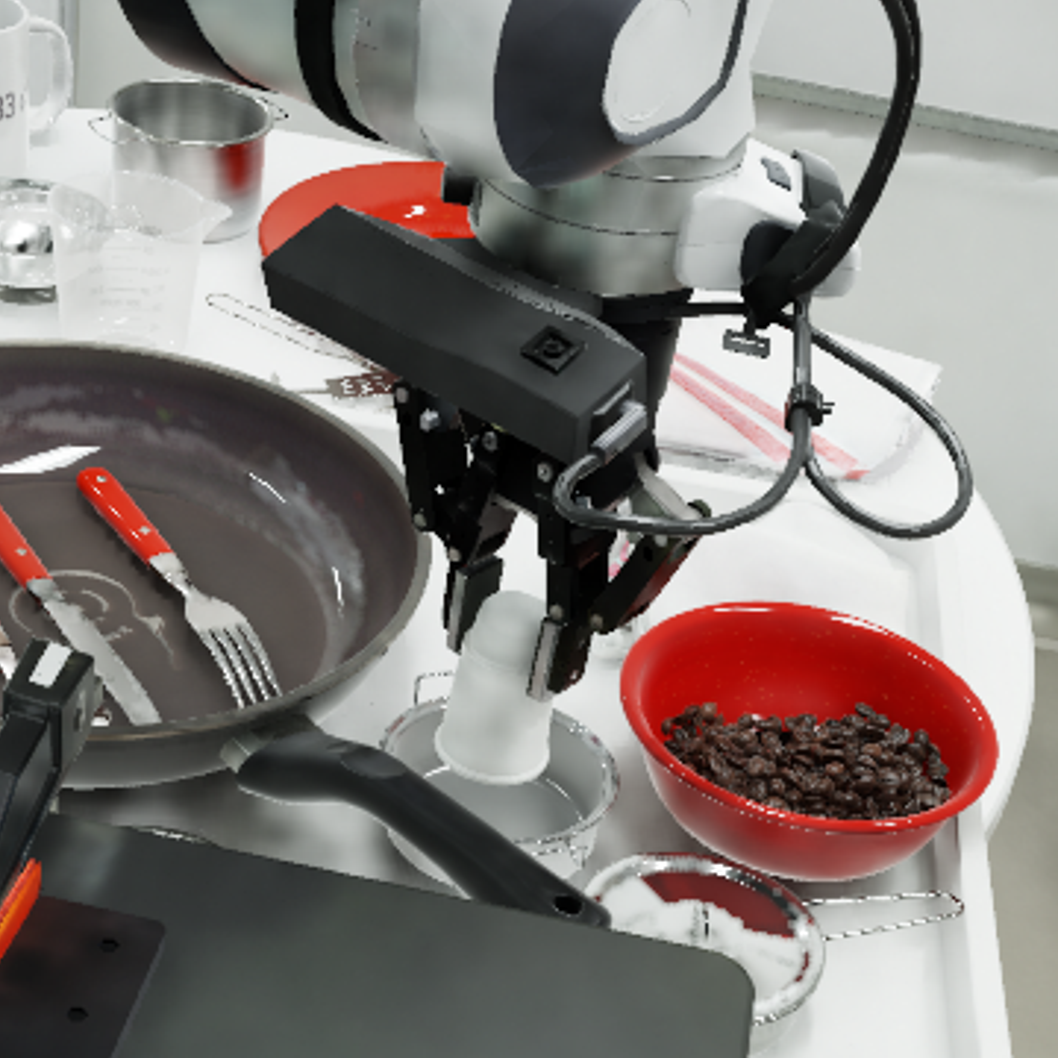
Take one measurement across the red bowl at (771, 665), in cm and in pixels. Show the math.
Actual size ≈ 15.5 cm
Edges: (620, 681), (975, 799)
Apparent size = sqrt((975 - 620)^2 + (799 - 681)^2) = 374 px
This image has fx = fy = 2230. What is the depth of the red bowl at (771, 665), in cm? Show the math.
Depth = focal length * actual size / apparent size = 2230 * 15.5 / 374 = 92.4 cm
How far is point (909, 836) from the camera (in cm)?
91.3
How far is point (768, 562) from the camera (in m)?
1.039
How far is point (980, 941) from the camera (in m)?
0.889
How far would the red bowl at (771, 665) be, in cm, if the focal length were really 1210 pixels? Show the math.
Depth = focal length * actual size / apparent size = 1210 * 15.5 / 374 = 50.1 cm
